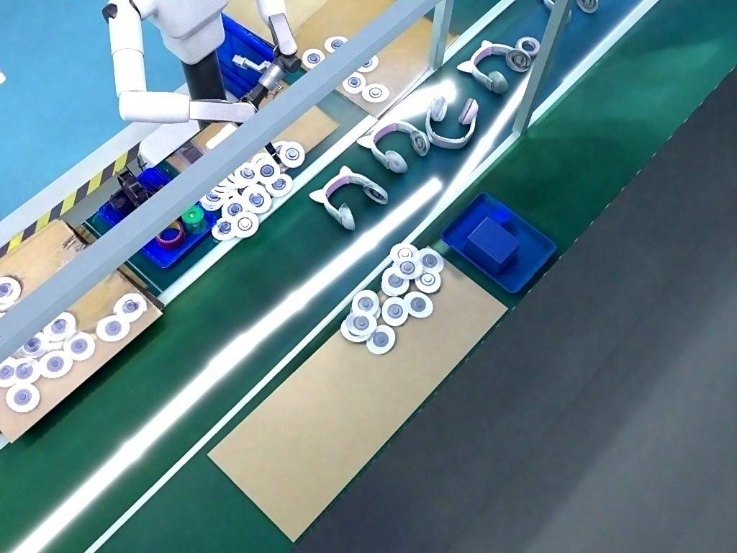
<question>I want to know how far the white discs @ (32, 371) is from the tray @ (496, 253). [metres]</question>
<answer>around 1.44 m</answer>
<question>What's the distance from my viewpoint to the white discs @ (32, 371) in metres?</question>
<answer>around 2.18 m</answer>
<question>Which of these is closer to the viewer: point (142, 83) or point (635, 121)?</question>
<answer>point (142, 83)</answer>
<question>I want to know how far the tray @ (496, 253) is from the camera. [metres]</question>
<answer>around 2.37 m</answer>
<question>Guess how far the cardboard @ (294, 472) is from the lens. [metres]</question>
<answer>around 2.14 m</answer>
